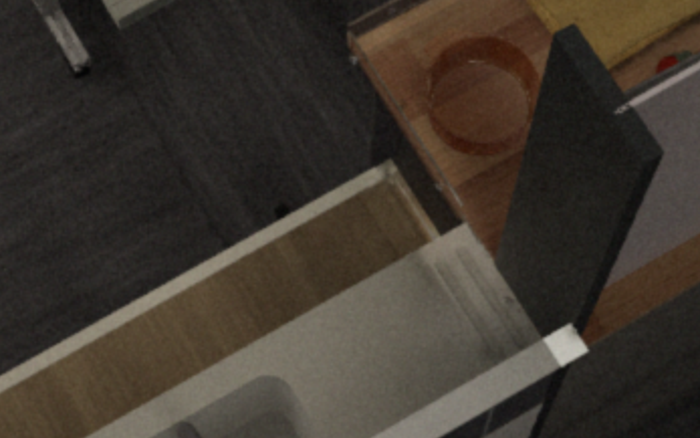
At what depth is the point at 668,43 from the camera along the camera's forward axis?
58.95 inches

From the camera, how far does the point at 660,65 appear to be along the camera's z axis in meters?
1.46

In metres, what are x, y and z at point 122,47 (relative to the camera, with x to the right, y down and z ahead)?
(-0.249, -0.188, 2.144)

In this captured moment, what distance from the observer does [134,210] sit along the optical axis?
208.4cm

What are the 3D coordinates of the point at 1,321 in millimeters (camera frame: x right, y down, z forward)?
(-365, 108, 2044)

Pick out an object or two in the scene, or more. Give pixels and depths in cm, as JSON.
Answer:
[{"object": "clear orange pot", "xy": [489, 85], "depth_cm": 148.4}]

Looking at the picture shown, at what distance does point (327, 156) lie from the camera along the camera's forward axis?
6.905 feet

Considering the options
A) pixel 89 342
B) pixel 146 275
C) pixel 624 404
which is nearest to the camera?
pixel 89 342

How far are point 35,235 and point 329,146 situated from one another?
0.33 meters

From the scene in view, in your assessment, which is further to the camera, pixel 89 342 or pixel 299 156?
pixel 299 156

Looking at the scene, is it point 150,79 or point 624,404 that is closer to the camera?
point 624,404

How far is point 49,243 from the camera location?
81.58 inches

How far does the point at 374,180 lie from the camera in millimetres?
1586

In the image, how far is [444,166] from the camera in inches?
57.68

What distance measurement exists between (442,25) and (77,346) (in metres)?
0.38

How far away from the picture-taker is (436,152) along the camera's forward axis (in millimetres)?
1469

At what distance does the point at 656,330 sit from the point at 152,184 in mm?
730

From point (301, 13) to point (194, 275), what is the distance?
660mm
